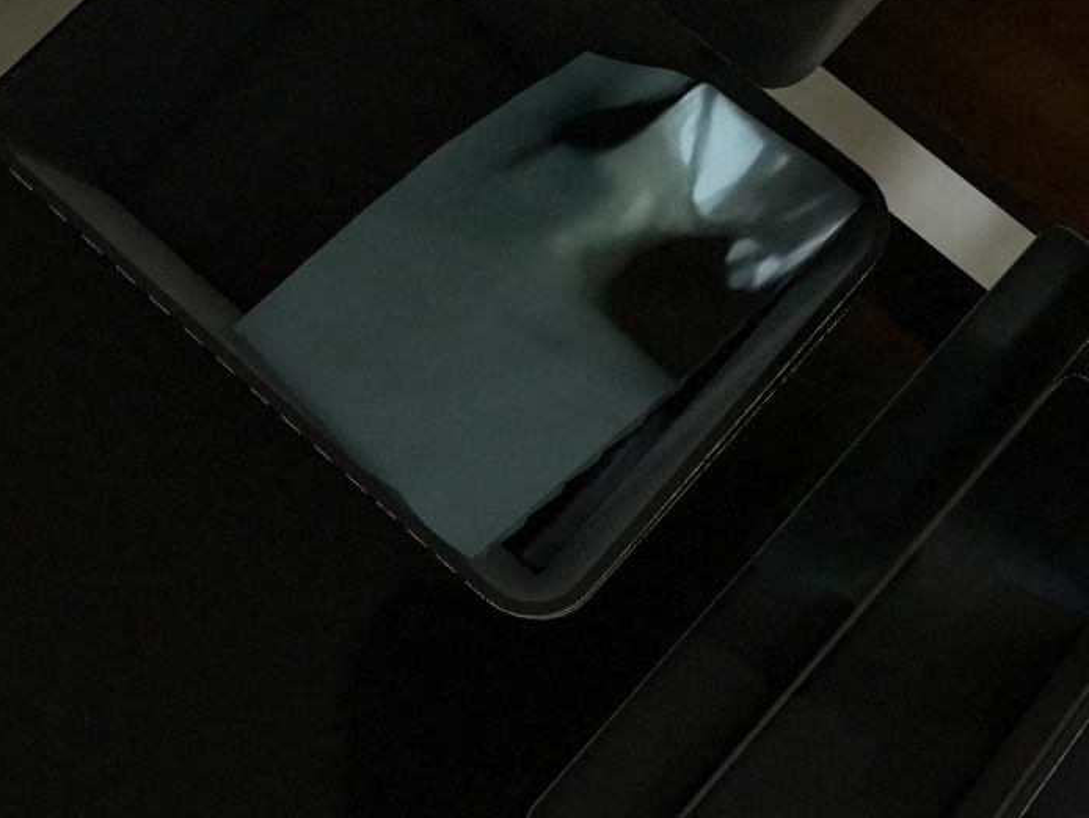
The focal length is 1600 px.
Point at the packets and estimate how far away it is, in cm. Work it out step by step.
Location: (559, 314)
Endpoints: (349, 453), (738, 105)
Size in pixels = sqrt((738 - 349)^2 + (453 - 105)^2) = 522 px
Physical size ≈ 22.7 cm
Depth = focal length * physical size / size in pixels = 1600 * 22.7 / 522 = 69.6 cm
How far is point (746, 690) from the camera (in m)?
0.681
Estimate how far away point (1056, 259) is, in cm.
72.7
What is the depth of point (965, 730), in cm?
65.1
